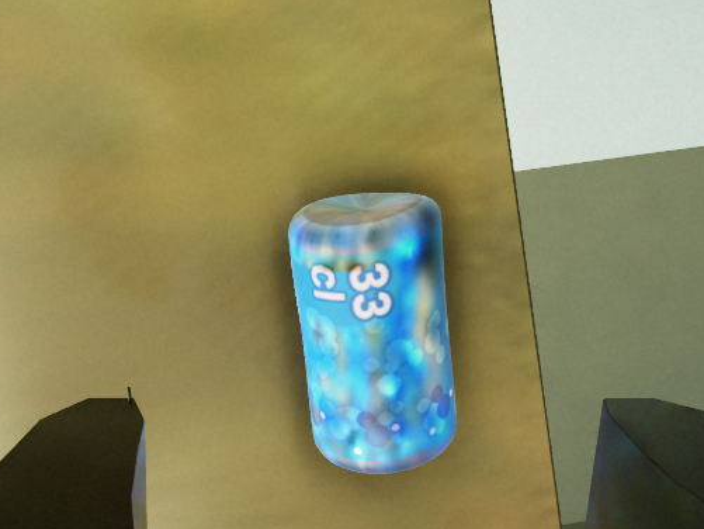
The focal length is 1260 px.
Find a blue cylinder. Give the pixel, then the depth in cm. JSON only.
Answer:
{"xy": [385, 394], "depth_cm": 17.7}

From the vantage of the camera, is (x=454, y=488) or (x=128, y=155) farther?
(x=454, y=488)

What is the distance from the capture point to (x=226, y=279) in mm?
192

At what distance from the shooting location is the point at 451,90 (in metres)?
0.189

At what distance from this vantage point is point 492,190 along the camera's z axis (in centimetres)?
19.3

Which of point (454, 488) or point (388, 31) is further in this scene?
point (454, 488)

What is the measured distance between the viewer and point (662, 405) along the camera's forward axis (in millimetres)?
139

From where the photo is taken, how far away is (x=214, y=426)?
0.199 metres

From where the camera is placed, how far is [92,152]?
0.605 feet

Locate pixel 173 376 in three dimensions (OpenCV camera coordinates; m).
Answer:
(-0.028, 0.017, 0.196)

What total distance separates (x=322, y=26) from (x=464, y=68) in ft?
0.071

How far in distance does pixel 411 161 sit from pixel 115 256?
0.047 metres

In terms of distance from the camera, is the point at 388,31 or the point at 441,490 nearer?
the point at 388,31

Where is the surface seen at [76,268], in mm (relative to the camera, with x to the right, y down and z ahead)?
(-42, 0, 189)

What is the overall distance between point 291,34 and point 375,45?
12 millimetres

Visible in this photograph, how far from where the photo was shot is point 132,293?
0.627 feet

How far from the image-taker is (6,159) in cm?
18.3
